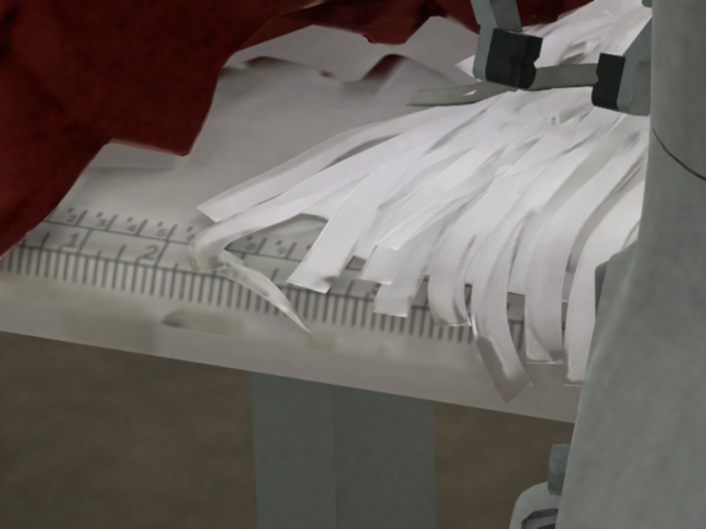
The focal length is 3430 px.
Operator: what is distance of the loose white strip at <415, 221> to the camera
Reply in plain English.
Robot: Somewhere near 42.3 in.
Operator: At what distance from the camera does the spot at <469, 277> appear? Reply in plain English.
Robot: Somewhere near 42.2 in.
Operator: Estimate how far from the lens the spot at <434, 196> is. Reply in plain English.
Robot: I'd say 43.0 in.
